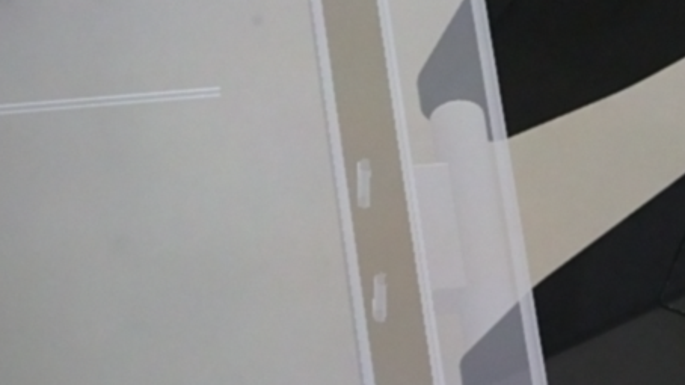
distance from camera to the spot at pixel [574, 304] - 45.4 cm
the spot at pixel [632, 150]–the spot at pixel [676, 227] distance - 26.4 cm
camera proximity the spot at pixel [676, 227] vs the spot at pixel [536, 171] - the spot at pixel [676, 227]
depth at the spot at pixel [552, 80] - 48.5 cm
straight-line distance the spot at pixel [552, 80] to the spot at pixel [566, 360] - 3.8 cm
depth to the spot at pixel [540, 156] - 70.4 cm
